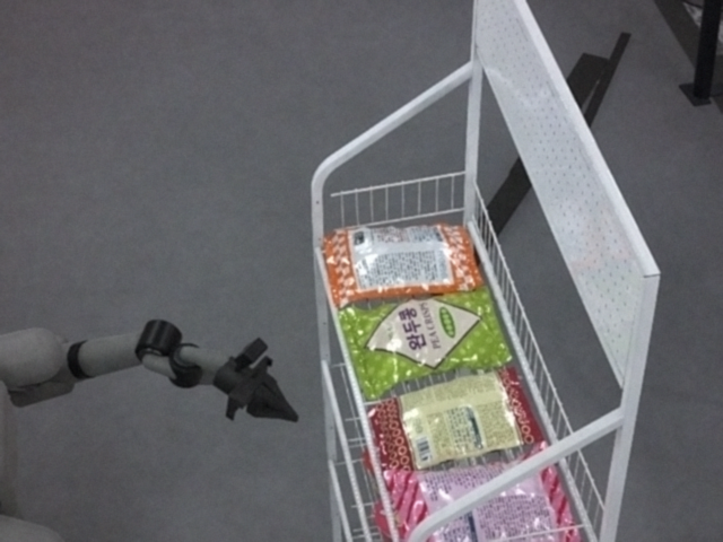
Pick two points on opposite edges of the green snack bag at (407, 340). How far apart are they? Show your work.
Actual size ≈ 22.0 cm
Edge pixels: (351, 356), (496, 317)
Apparent size = √((496 − 351)² + (356 − 317)²) = 150 px
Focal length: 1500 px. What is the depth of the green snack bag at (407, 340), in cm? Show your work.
Depth = focal length × actual size / apparent size = 1500 × 22.0 / 150 = 220.0 cm
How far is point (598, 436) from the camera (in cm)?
170.9
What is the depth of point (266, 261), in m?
3.592
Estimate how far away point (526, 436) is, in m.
2.032
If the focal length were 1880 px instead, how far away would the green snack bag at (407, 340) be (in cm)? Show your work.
Depth = focal length × actual size / apparent size = 1880 × 22.0 / 150 = 275.7 cm
